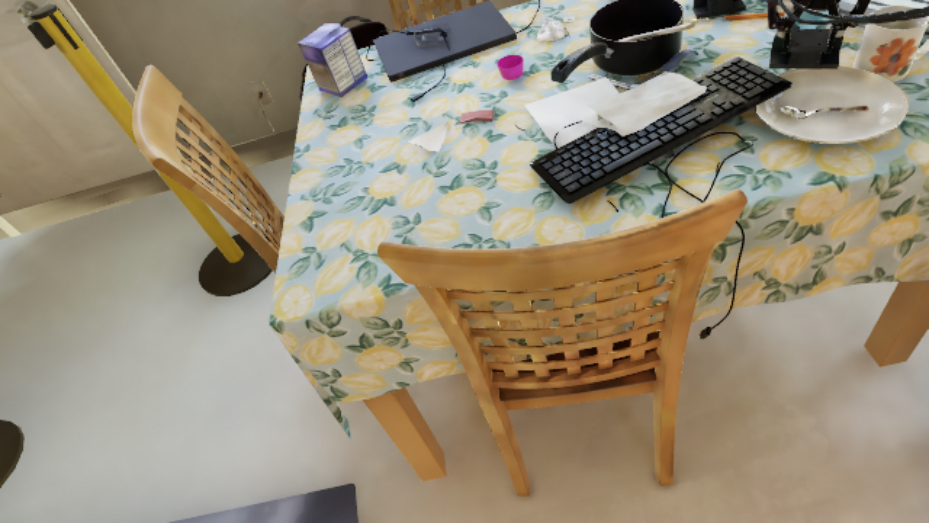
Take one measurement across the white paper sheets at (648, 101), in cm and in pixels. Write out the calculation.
Real size ≈ 19.3 cm
Edge pixels: (595, 125), (695, 82)
Size in the image = √((695 − 595)² + (125 − 82)²) = 109 px
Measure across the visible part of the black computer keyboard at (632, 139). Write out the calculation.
Real size ≈ 44.8 cm
Edge pixels: (548, 184), (767, 69)
Size in the image = √((767 − 548)² + (184 − 69)²) = 247 px
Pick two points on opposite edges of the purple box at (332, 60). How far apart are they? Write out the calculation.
Real size ≈ 12.4 cm
Edge pixels: (310, 70), (357, 49)
Size in the image = √((357 − 310)² + (70 − 49)²) = 51 px
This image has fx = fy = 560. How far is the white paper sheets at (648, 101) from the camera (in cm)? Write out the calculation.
Distance from the camera = focal length × real size ÷ size in the image = 560 × 19.3 ÷ 109 = 99.2 cm
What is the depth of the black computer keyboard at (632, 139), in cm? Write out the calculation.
Distance from the camera = focal length × real size ÷ size in the image = 560 × 44.8 ÷ 247 = 101.6 cm
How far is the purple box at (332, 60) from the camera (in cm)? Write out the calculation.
Distance from the camera = focal length × real size ÷ size in the image = 560 × 12.4 ÷ 51 = 136.2 cm
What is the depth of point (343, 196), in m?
1.101
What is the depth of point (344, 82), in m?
1.355
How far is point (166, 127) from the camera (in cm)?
117.9
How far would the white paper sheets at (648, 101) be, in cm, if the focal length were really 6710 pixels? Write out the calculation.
Distance from the camera = focal length × real size ÷ size in the image = 6710 × 19.3 ÷ 109 = 1188.1 cm
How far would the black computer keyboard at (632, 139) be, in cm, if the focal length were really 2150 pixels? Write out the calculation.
Distance from the camera = focal length × real size ÷ size in the image = 2150 × 44.8 ÷ 247 = 390.0 cm
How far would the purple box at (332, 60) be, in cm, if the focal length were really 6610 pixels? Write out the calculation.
Distance from the camera = focal length × real size ÷ size in the image = 6610 × 12.4 ÷ 51 = 1607.1 cm
